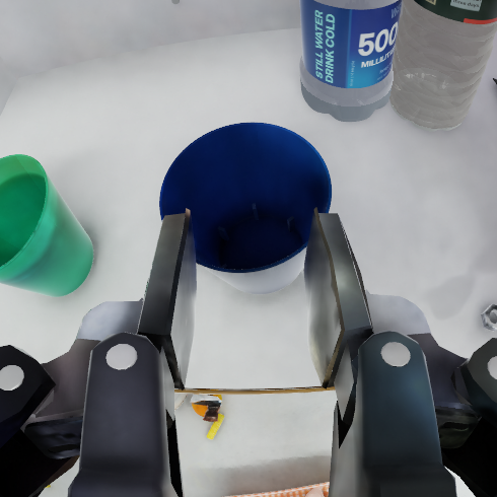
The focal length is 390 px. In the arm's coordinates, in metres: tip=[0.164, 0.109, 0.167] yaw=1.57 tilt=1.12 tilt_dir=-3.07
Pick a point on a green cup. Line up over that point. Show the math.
Green cup: pixel (24, 223)
Spot straight below the gripper: (281, 335)
Offset right in the picture: about -0.178 m
Offset up in the picture: about 0.072 m
Picture right, in the arm's axes = (cos(yaw), sin(yaw)) = (cos(1.57), sin(1.57)) = (0.001, 1.000)
Picture up, in the arm's axes = (-sin(yaw), cos(yaw)) = (-1.000, 0.001)
Move = offset right * picture right + offset up * picture up = -0.178 * (0.001, 1.000) + 0.072 * (-1.000, 0.001) = (-0.072, -0.178) m
Target = tip + move = (0.164, 0.109) + (-0.072, -0.178) = (0.092, -0.069) m
Distance to move = sqrt((-0.072)^2 + (-0.178)^2) = 0.192 m
Lined up to begin with (within 0.02 m)? 0.192 >= 0.02, so no
